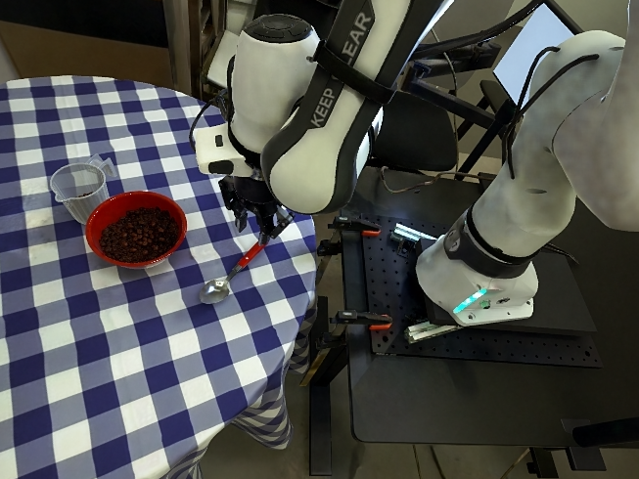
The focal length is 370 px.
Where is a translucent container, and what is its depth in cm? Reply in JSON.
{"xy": [67, 193], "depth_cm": 66.3}
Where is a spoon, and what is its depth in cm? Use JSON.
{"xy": [209, 292], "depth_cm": 65.2}
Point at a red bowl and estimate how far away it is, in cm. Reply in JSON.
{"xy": [125, 203], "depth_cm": 67.8}
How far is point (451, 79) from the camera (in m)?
1.687
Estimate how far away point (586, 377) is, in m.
0.682
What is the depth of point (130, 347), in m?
0.587
